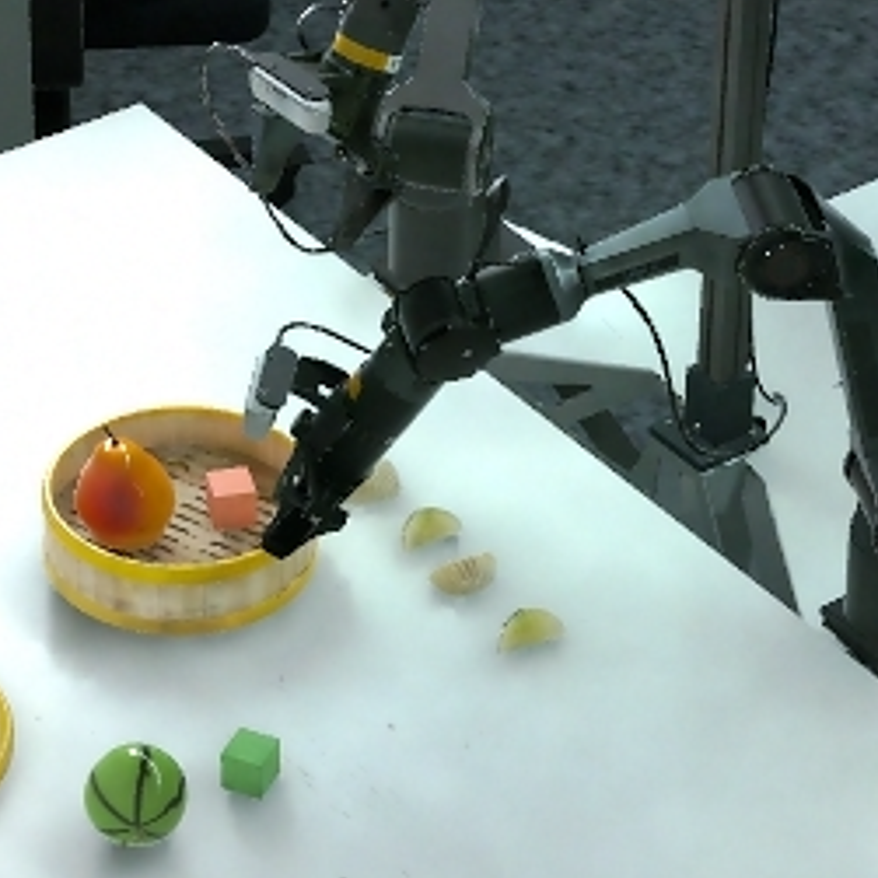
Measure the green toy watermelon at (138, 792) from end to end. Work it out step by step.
True span: about 7.5 cm
Endpoints: (99, 832), (172, 759)
Span in the image = sqrt((172 - 99)^2 + (832 - 759)^2) = 103 px
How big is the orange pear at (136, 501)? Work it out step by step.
True span: about 8.0 cm
Endpoints: (80, 473), (171, 519)
Span in the image = sqrt((171 - 80)^2 + (519 - 473)^2) = 102 px
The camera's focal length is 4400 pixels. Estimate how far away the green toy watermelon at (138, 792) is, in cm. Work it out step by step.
Distance = focal length * true span / span in the image = 4400 * 7.5 / 103 = 320.4 cm
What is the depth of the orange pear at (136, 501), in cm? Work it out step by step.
Distance = focal length * true span / span in the image = 4400 * 8.0 / 102 = 345.1 cm
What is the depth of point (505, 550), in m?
3.547
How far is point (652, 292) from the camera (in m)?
3.889
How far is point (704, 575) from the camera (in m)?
3.528
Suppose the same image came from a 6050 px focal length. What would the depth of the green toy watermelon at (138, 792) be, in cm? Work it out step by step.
Distance = focal length * true span / span in the image = 6050 * 7.5 / 103 = 440.5 cm
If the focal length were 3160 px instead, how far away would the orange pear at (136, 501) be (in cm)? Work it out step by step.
Distance = focal length * true span / span in the image = 3160 * 8.0 / 102 = 247.8 cm
